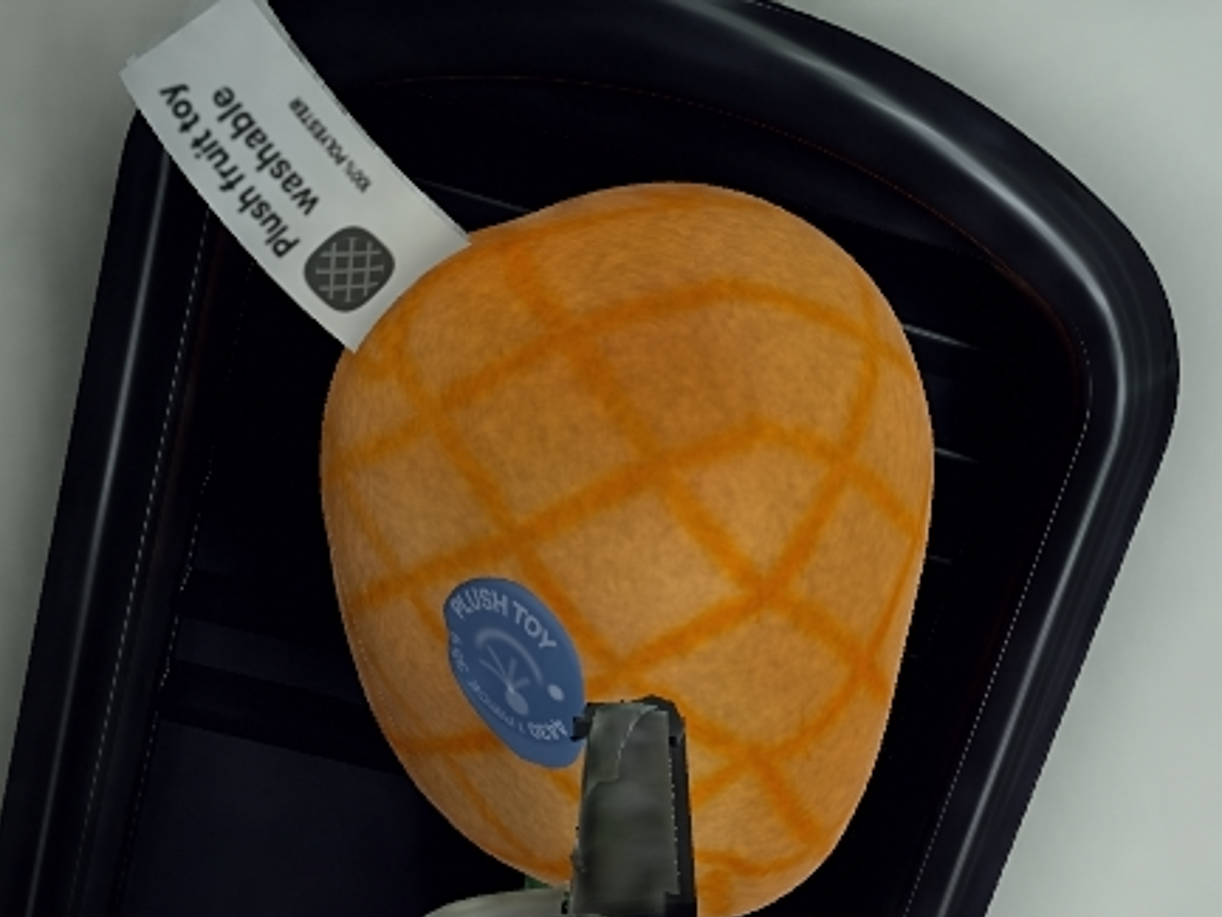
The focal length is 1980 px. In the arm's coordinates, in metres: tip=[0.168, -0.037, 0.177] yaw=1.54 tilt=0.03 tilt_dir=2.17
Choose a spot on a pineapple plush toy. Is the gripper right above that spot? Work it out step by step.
Pineapple plush toy: pixel (622, 483)
Going straight down, the gripper lands at: (916, 494)
Error right in the image ≈ -0.038 m
Error up in the image ≈ 0.010 m
Image right, in the arm's axes = (cos(yaw), sin(yaw)) = (cos(1.54), sin(1.54)) = (0.031, 1.000)
Image up, in the arm's axes = (-sin(yaw), cos(yaw)) = (-1.000, 0.031)
Move = error right * image right + error up * image up = -0.038 * (0.031, 1.000) + 0.010 * (-1.000, 0.031) = (-0.011, -0.038) m
New position = tip + move = (0.168, -0.037) + (-0.011, -0.038) = (0.157, -0.075) m
Length of the move = sqrt((-0.011)^2 + (-0.038)^2) = 0.040 m
Lined up (within 0.02 m)? 0.040 >= 0.02, so no
